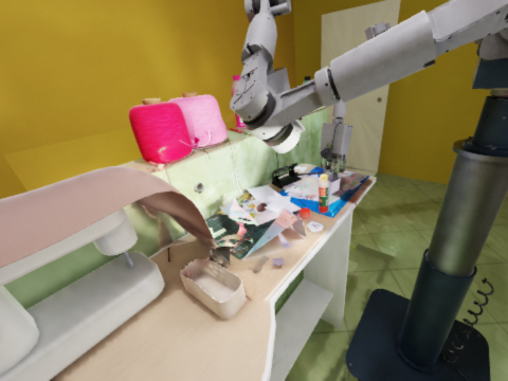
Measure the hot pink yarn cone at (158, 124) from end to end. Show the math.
Real size ≈ 16.1 cm
Endpoints: (149, 98), (171, 161)
Size in pixels = √((171 − 149)² + (161 − 98)²) = 67 px
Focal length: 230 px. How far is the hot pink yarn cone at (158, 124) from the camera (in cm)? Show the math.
Depth = focal length × real size / size in pixels = 230 × 16.1 / 67 = 55.3 cm
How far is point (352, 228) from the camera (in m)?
2.280
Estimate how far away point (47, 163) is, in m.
1.511
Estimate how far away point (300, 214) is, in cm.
70.4
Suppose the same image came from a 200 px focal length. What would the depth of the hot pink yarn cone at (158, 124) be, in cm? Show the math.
Depth = focal length × real size / size in pixels = 200 × 16.1 / 67 = 48.1 cm
